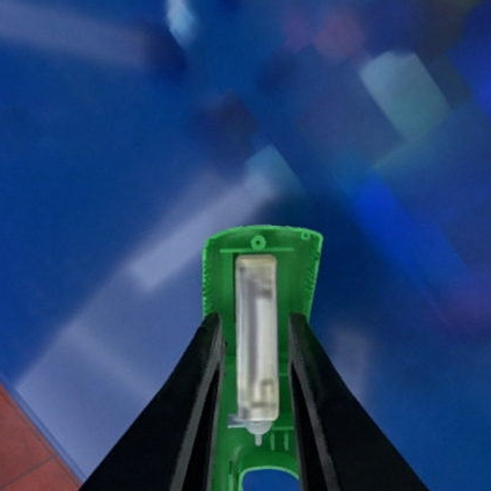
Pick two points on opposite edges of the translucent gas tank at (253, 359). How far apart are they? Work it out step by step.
Real size: about 6.0 cm
Endpoints: (253, 255), (253, 433)
Size in pixels = 433 - 255 = 178 px
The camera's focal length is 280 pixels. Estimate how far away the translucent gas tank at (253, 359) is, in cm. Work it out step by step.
Depth = focal length * real size / size in pixels = 280 * 6.0 / 178 = 9.4 cm
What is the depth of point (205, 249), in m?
0.098
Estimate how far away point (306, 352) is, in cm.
7.5
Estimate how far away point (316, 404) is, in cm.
6.0
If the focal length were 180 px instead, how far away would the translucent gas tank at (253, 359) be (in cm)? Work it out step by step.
Depth = focal length * real size / size in pixels = 180 * 6.0 / 178 = 6.1 cm
